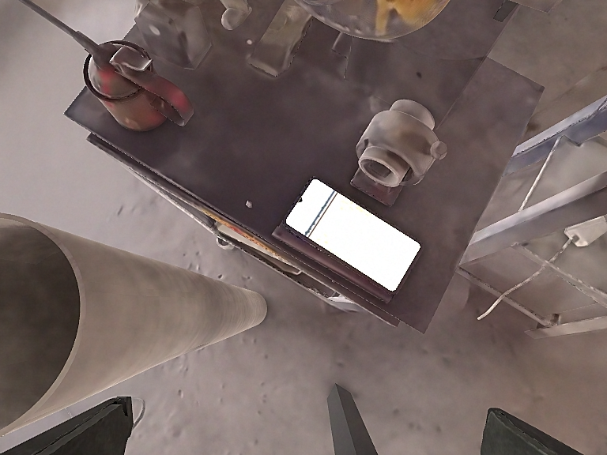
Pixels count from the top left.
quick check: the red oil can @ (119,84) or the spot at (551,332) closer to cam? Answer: The red oil can @ (119,84).
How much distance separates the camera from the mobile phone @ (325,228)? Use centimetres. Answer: 42.3cm.
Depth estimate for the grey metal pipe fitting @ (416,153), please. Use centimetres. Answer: 32.7cm.
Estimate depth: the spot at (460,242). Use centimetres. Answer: 43.6cm.
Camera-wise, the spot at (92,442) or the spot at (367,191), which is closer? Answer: The spot at (92,442).
